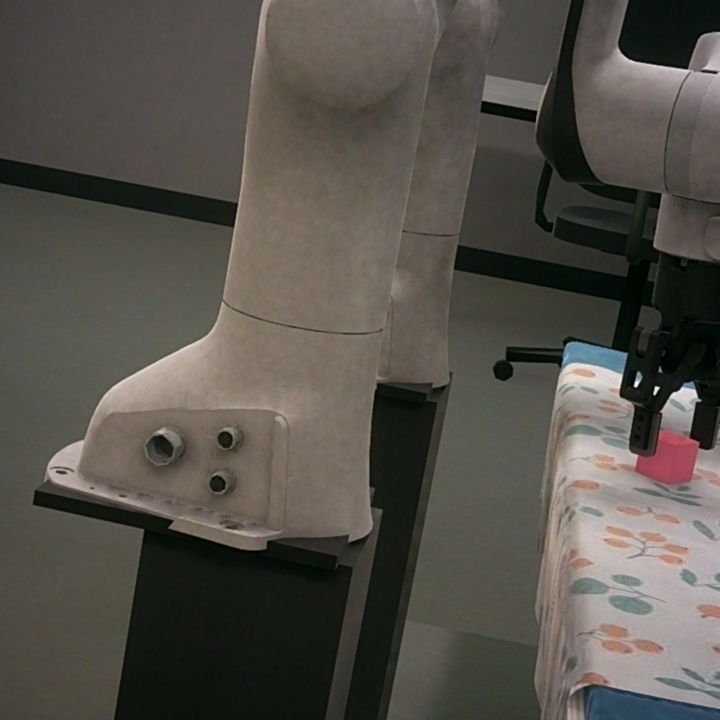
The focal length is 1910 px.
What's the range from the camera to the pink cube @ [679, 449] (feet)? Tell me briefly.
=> The pink cube @ [679, 449] is at a depth of 5.2 ft.
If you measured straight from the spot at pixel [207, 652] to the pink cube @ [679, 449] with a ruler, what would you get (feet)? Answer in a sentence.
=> In the real scene, the spot at pixel [207, 652] and the pink cube @ [679, 449] are separated by 1.6 ft, point to point.
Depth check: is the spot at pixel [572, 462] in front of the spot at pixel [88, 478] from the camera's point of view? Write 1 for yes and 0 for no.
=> 0
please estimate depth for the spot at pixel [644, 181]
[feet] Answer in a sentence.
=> In this image, the depth of the spot at pixel [644, 181] is roughly 4.8 ft.
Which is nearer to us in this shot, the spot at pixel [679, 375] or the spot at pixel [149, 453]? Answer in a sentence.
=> Of the spot at pixel [679, 375] and the spot at pixel [149, 453], the camera is closer to the spot at pixel [149, 453].
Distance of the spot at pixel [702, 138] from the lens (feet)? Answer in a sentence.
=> The camera is separated from the spot at pixel [702, 138] by 4.6 ft.
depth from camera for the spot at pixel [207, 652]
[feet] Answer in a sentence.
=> From the lens, the spot at pixel [207, 652] is about 4.2 ft away.
